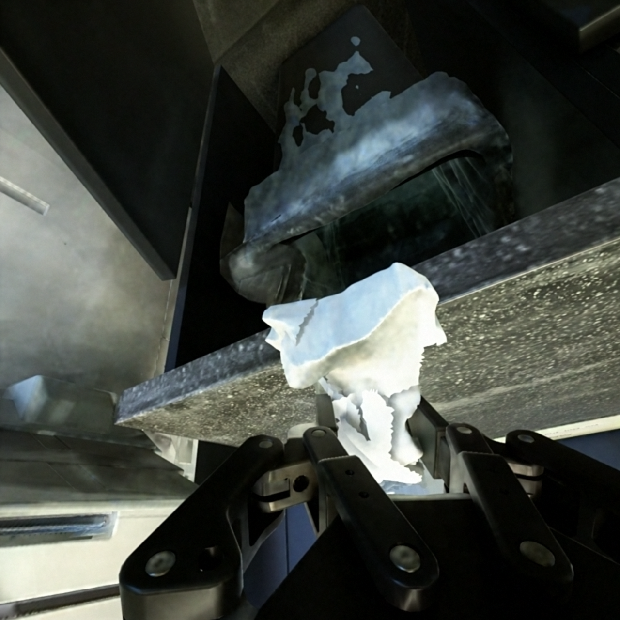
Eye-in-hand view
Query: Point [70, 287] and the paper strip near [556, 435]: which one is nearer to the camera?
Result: The paper strip near [556, 435]
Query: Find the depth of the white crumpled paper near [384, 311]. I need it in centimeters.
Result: 12.6 cm
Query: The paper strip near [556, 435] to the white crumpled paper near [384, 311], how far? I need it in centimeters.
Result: 62.7 cm
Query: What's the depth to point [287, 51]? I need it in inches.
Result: 31.8 in
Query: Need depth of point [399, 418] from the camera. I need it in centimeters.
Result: 14.5 cm
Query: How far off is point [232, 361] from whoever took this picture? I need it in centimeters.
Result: 27.4 cm
